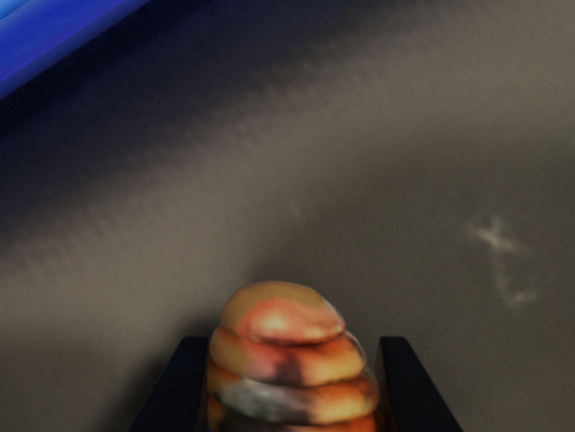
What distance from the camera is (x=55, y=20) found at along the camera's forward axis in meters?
0.088

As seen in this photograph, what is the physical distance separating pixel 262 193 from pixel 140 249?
0.090 ft

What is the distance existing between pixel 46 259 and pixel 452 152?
0.085 metres

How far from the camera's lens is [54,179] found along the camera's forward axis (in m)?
0.148

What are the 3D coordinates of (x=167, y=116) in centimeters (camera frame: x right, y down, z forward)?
(-2.5, -2.0, 14.7)

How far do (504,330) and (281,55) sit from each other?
0.234ft

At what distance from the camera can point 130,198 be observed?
147 mm

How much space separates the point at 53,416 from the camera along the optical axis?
0.147 meters

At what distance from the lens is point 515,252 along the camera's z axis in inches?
5.72

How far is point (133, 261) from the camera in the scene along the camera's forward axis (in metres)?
0.147

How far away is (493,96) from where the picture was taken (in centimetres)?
14.6

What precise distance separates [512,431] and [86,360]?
87 millimetres

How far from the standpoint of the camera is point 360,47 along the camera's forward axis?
147 mm

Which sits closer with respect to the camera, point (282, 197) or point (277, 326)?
point (277, 326)

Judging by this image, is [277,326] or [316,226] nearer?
[277,326]

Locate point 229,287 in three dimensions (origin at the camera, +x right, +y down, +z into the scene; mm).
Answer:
(-12, 14, 147)

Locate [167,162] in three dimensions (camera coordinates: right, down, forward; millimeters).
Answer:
(-25, -11, 147)

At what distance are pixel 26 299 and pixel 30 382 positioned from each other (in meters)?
0.017

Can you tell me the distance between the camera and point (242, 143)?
0.147m

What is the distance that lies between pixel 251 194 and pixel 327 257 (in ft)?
0.065
